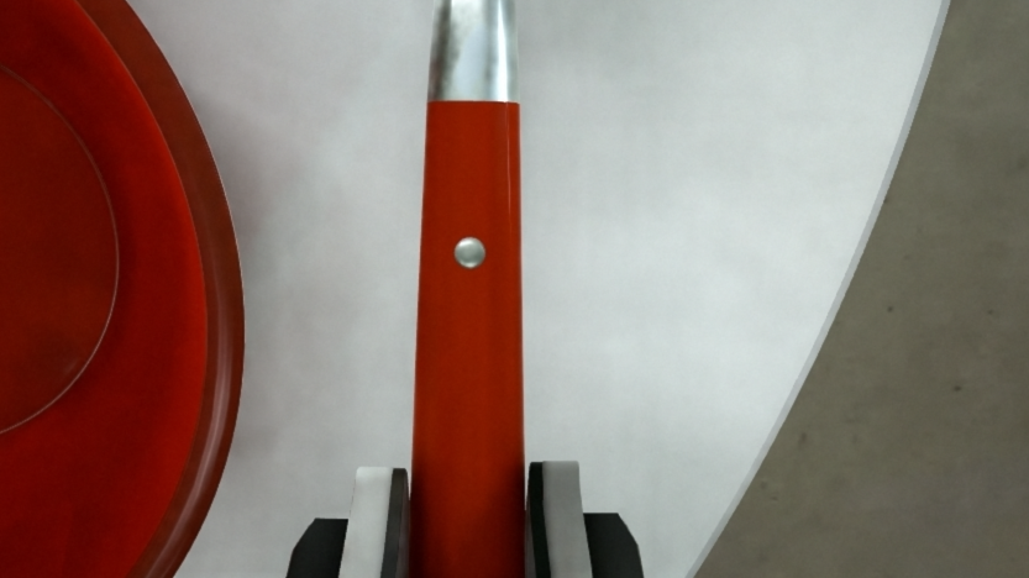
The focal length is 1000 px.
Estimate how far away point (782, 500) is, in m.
1.006
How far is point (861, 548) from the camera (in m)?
1.016
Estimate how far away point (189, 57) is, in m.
0.205
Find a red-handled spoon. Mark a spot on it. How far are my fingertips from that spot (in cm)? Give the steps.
Where the fingertips would meet: pixel (466, 504), depth ≈ 13.8 cm
Red-handled spoon: pixel (482, 360), depth ≈ 13.2 cm
Ahead = object depth - fingertip depth = 13.2 - 13.8 = -0.6 cm
Right of the fingertips ≈ 0.2 cm
Down from the fingertips ≈ -2.1 cm
Distance = sqrt(ahead^2 + right^2 + down^2) = sqrt((-0.6)^2 + 0.2^2 + (-2.1)^2) = 2.2 cm
